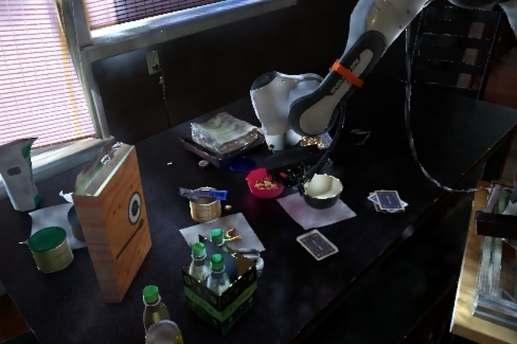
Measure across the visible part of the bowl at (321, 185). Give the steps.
Real size: about 11.6 cm
Opposite edges: (306, 203), (339, 179)
Apparent size = sqrt((339 - 306)^2 + (203 - 179)^2) = 41 px
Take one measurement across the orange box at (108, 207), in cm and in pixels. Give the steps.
Real size: about 32.9 cm
Opposite edges: (99, 150), (124, 295)
Apparent size = sqrt((124 - 99)^2 + (295 - 150)^2) = 147 px
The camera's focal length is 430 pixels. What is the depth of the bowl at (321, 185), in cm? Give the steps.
Distance from the camera = focal length * real size / apparent size = 430 * 11.6 / 41 = 121.7 cm
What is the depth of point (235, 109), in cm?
179.0
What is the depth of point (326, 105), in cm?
87.9
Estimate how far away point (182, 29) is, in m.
2.155
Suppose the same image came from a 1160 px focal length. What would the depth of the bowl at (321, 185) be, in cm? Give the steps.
Distance from the camera = focal length * real size / apparent size = 1160 * 11.6 / 41 = 328.2 cm
